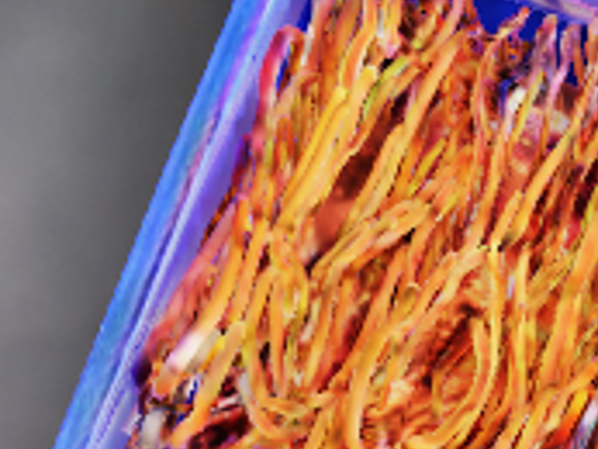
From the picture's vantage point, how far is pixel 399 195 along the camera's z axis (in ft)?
4.647

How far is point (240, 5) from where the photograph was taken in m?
1.347

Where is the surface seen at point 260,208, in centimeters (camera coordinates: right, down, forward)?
(-1.7, -0.7, 136.9)

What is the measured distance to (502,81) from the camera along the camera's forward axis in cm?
143.3

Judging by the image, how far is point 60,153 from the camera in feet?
7.292

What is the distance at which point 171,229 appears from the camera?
133.9 centimetres

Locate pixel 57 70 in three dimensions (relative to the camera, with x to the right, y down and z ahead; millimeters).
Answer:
(-174, -110, 2228)

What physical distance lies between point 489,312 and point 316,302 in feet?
0.255

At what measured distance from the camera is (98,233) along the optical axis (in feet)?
7.269

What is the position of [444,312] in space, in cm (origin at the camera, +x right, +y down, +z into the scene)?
(6.6, 4.0, 140.7)

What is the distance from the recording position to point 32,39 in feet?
7.321

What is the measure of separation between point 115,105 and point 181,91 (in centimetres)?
4.8

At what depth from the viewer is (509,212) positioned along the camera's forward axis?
1.392 m

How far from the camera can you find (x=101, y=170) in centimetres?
222.0
